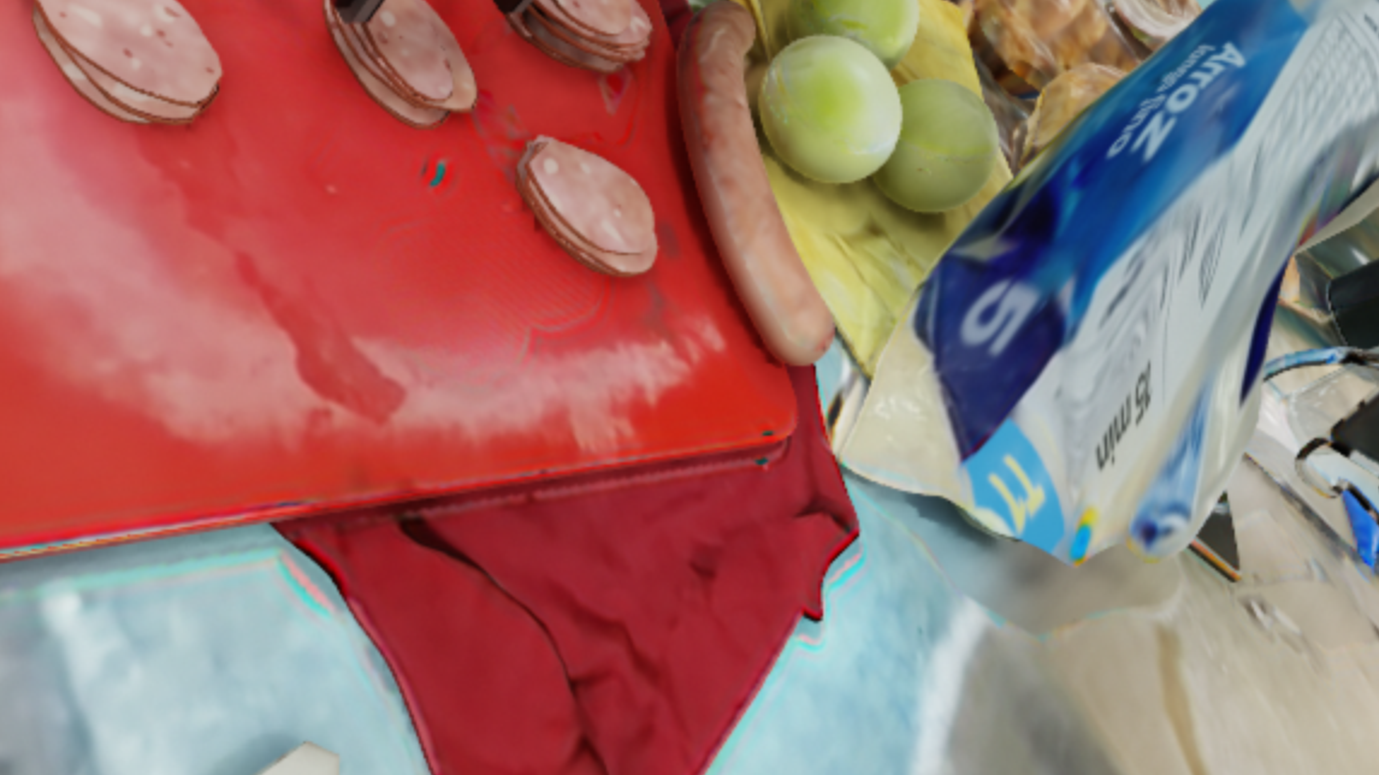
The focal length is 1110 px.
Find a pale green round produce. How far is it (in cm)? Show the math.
Pixel: (853, 123)
Endpoints: (830, 36), (830, 182)
Apparent size = 182 - 36 = 146 px
Physical size ≈ 7.1 cm
Distance from the camera = focal length * physical size / apparent size = 1110 * 7.1 / 146 = 54.0 cm
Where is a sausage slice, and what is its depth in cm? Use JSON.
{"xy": [374, 90], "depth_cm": 39.6}
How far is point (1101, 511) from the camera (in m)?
0.516
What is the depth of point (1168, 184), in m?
0.467
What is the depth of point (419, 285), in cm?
37.6
